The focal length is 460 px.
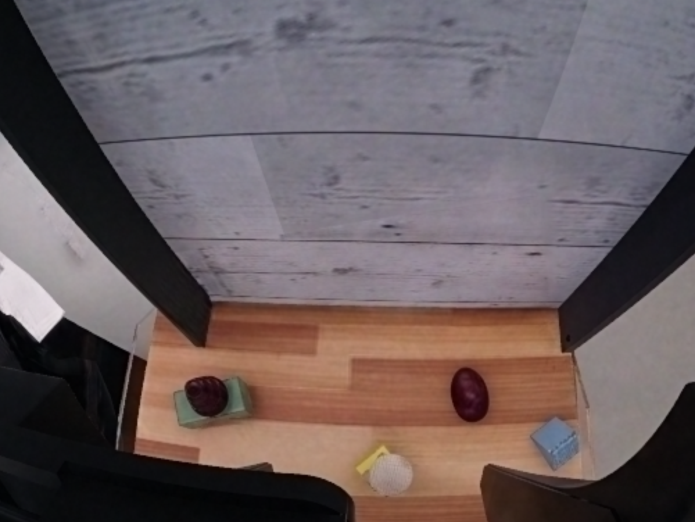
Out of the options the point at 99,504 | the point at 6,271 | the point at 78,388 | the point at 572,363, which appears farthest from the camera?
the point at 6,271

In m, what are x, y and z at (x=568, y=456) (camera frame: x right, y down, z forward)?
(0.184, 0.167, 0.332)

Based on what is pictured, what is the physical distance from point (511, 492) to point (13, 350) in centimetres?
55.1

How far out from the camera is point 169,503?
3.6cm

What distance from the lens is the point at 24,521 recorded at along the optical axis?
3.7cm

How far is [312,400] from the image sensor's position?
377 mm

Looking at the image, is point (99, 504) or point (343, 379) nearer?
point (99, 504)

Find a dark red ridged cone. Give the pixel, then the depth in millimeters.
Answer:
(211, 396), 328 millimeters

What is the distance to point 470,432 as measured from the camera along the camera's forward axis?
35.5 cm

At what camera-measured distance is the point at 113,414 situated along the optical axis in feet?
1.771

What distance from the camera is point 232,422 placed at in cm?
37.1

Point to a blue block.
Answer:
(548, 439)

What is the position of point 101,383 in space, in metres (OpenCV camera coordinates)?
(-0.323, 0.163, 0.528)

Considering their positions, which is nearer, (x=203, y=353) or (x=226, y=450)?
(x=226, y=450)

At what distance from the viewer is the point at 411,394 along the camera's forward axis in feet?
1.227

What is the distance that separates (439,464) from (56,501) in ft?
1.174

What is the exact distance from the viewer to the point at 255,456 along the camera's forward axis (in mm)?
358

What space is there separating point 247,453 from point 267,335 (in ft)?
0.352

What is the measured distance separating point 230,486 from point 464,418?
35.5 cm

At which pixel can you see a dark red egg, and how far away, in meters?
(468,383), 0.360 meters

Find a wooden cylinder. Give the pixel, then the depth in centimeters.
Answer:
(391,471), 27.1 centimeters
